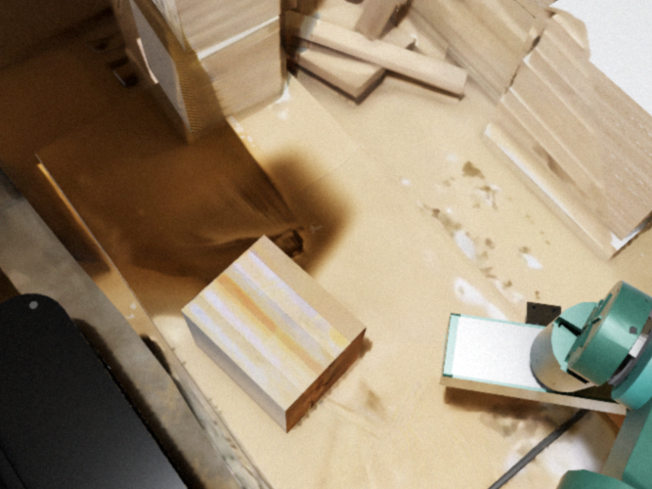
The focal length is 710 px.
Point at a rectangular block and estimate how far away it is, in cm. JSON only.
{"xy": [333, 317], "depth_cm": 58.8}
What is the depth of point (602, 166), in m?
0.716
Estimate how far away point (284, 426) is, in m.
0.621
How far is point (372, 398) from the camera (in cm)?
66.6
